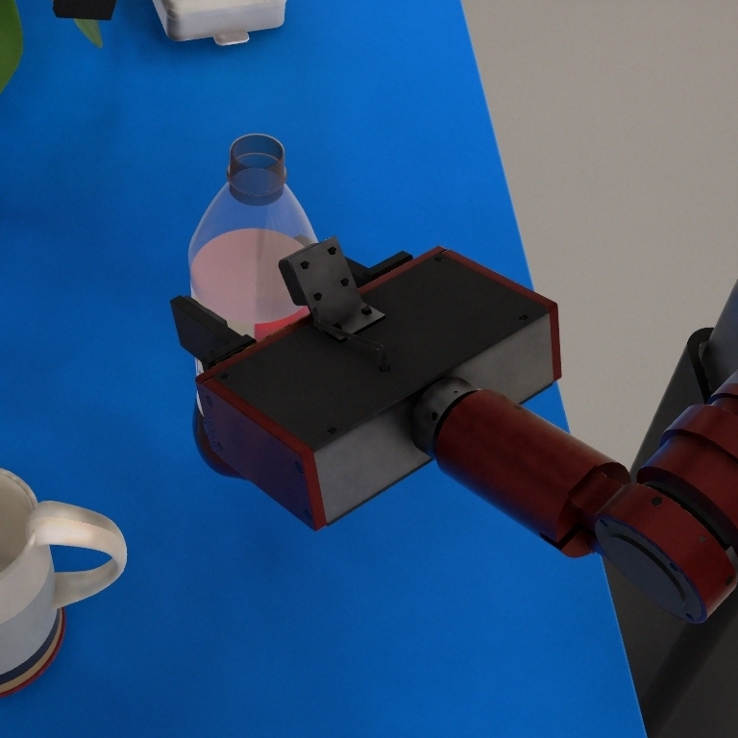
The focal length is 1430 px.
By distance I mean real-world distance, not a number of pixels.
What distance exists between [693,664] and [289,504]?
0.431m

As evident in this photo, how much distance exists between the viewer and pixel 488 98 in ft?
7.339

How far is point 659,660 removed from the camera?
98.2 cm

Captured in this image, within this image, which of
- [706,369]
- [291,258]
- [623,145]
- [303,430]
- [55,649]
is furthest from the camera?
[623,145]

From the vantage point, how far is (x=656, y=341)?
1.964m

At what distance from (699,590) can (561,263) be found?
1.536 metres

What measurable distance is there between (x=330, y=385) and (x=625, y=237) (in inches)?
59.68

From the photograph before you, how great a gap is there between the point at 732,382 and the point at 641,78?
1831mm

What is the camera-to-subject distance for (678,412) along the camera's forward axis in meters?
0.934

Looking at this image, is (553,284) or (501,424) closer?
(501,424)

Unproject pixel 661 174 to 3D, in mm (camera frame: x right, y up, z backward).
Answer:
(444, 295, -2173)

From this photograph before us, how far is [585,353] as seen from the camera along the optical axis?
1938 millimetres

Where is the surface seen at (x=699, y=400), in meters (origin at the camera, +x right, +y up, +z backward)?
(0.207, -0.020, -0.900)

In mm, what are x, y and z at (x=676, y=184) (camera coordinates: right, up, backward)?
(464, 278, -2162)

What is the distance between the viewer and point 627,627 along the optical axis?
104.7cm

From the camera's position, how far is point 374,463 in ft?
2.044

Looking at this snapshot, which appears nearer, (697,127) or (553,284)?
(553,284)

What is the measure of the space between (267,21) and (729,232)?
3.931 ft

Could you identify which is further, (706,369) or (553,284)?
(553,284)

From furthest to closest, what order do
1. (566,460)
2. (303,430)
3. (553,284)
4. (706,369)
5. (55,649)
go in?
(553,284)
(706,369)
(55,649)
(303,430)
(566,460)

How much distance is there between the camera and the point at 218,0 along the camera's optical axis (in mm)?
1061

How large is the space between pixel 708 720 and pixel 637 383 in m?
0.926

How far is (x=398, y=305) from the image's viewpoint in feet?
2.215
